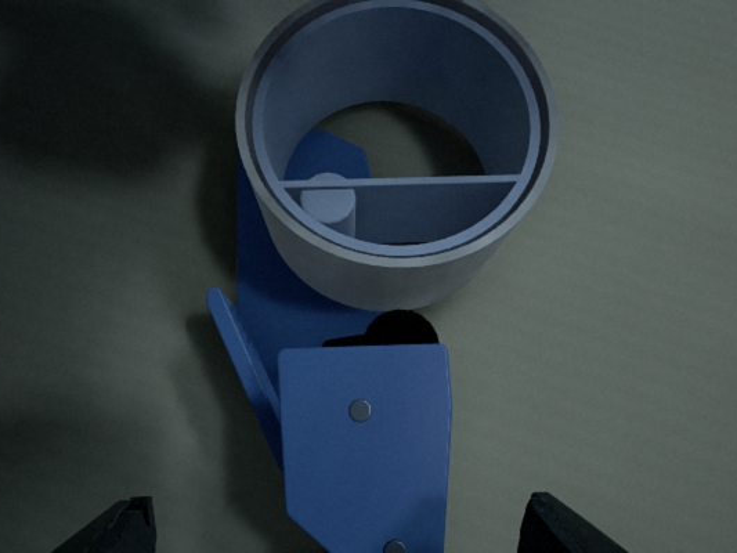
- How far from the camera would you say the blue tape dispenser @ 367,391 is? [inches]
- The camera is 4.9 inches from the blue tape dispenser @ 367,391.
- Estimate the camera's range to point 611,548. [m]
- Looks like 0.075 metres.
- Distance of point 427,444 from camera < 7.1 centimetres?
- no
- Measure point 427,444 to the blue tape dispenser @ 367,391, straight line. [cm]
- Straight line: 1.7 centimetres.
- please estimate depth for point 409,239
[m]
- Somewhere near 0.182 metres.
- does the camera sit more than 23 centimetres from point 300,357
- no
